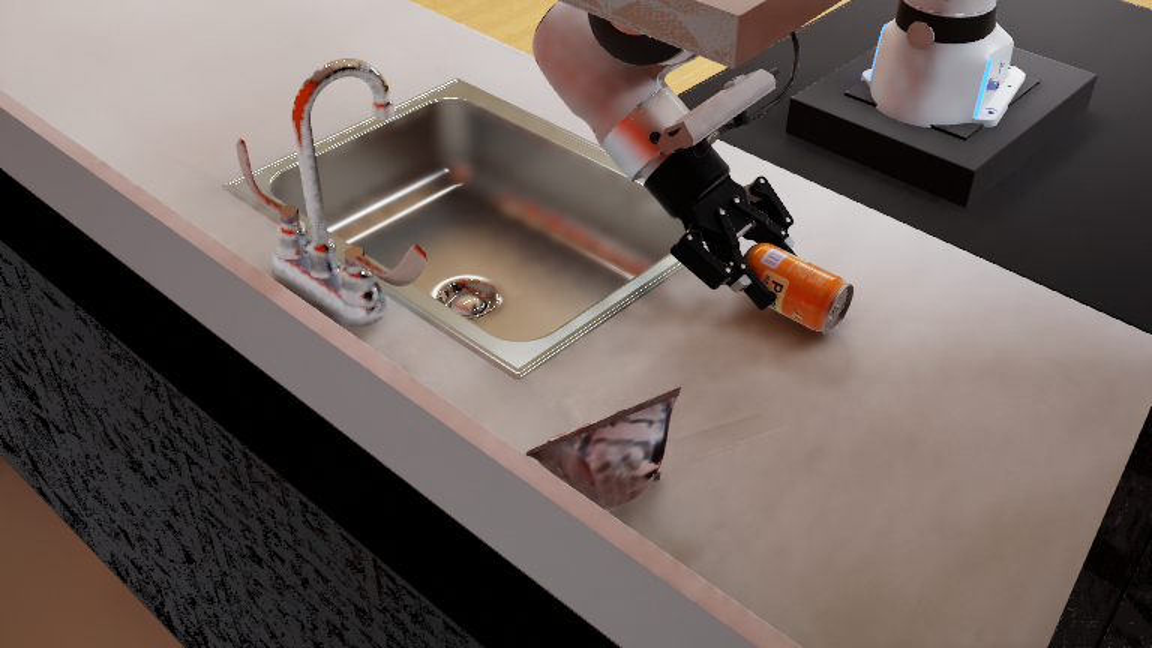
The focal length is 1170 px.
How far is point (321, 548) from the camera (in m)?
1.20
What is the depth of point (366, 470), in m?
1.19
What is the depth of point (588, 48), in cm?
110.8
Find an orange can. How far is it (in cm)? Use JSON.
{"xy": [782, 269], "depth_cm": 110.7}
